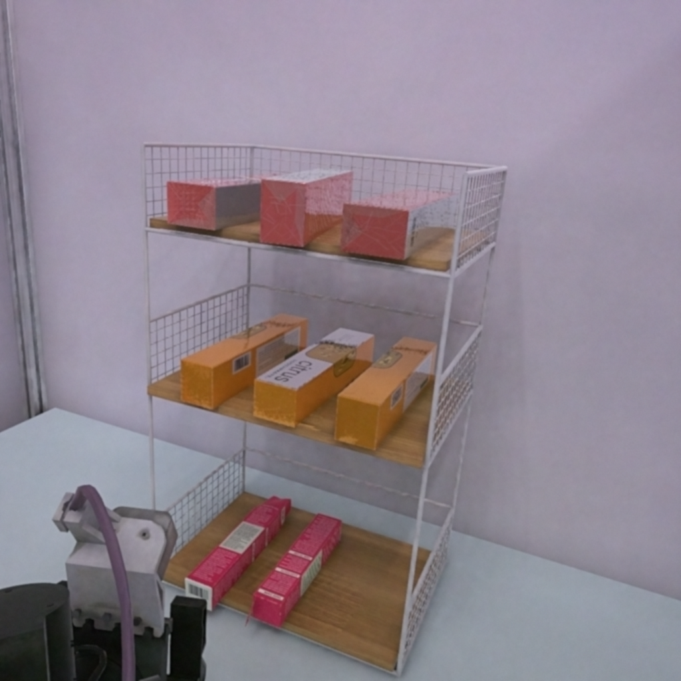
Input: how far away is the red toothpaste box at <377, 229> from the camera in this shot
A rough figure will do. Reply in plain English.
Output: From the viewpoint of this photo, the red toothpaste box at <377, 229> is 47 cm away.
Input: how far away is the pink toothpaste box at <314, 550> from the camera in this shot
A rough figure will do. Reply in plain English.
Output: From the viewpoint of this photo, the pink toothpaste box at <314, 550> is 71 cm away.
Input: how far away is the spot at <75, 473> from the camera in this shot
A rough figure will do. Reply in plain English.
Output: From the viewpoint of this photo, the spot at <75, 473> is 91 cm away.
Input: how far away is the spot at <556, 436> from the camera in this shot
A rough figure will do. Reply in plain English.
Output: From the viewpoint of this photo, the spot at <556, 436> is 75 cm away.
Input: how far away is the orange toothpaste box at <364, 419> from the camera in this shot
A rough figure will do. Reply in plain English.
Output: From the viewpoint of this photo, the orange toothpaste box at <364, 419> is 52 cm away.
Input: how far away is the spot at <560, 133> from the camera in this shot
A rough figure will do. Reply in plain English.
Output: From the viewpoint of this photo, the spot at <560, 133> is 66 cm away.
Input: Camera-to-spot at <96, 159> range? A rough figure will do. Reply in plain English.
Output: The distance from the camera to the spot at <96, 159> is 92 cm.
